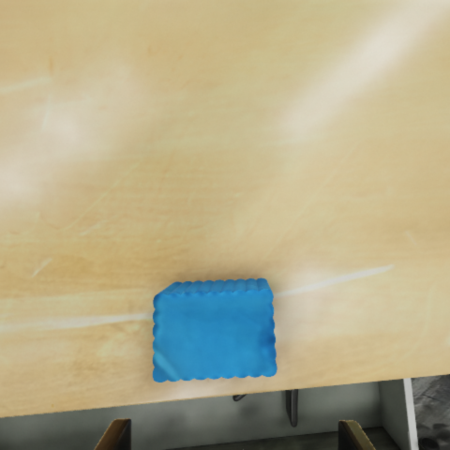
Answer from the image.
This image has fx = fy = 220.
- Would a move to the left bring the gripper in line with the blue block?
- Yes.
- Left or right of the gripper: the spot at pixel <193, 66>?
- Left.
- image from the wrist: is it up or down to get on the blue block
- Up.
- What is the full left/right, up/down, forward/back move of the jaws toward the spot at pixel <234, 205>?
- Right 0.1 centimetres, up 10.1 centimetres, forward 4.0 centimetres.
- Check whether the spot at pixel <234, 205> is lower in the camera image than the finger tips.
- No.
